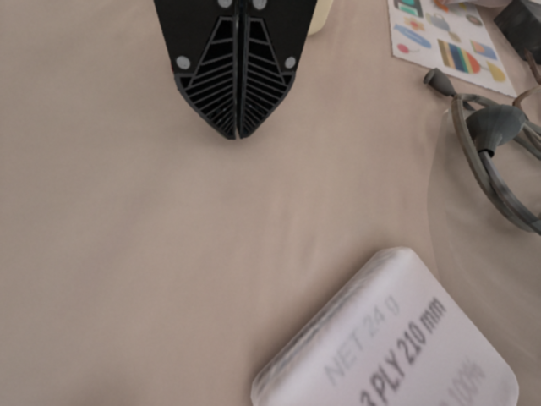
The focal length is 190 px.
How far apart, point to point, are pixel (400, 342) and pixel (373, 297), in meters? Just the number.
Answer:
0.019
Compared with pixel (422, 64), is pixel (498, 394) closer to the camera?
Answer:
yes
camera to pixel (387, 288) distance pls
Answer in meters. Just the number.
Answer:
0.089
Guess how far pixel (262, 397) is from the lens. Answer in meters. Just the number.
Answer:
0.068
Could you estimate how far pixel (400, 342) is from the camera, in meters? Just the number.
Answer:
0.081
